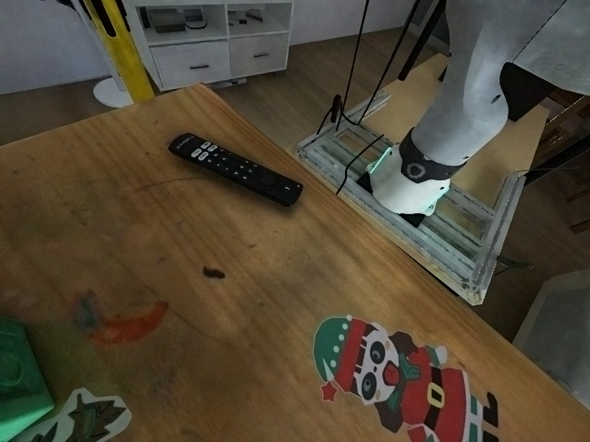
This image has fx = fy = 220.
Query: The spot at pixel (461,14) is further than the spot at pixel (224,307) by how much in centimetres? Leave out the unit.
Result: 8.6
Query: The spot at pixel (122,308) is further than the spot at pixel (143,437) by how much in centimetres? Leave out the unit.
Result: 3.2
Query: The spot at pixel (406,327) is further than the spot at pixel (200,351) by how much in centimetres? Leave out the unit.
Result: 3.5
Query: Tell me how far into the scene the black remote control at (277,187) sits, measured from the camera. Use centimetres. Leave out the unit.
Result: 23.7
Query: How far is the spot at pixel (544,425) from me, looking through this camera in centimetres? Leave out the unit.
Result: 18.2
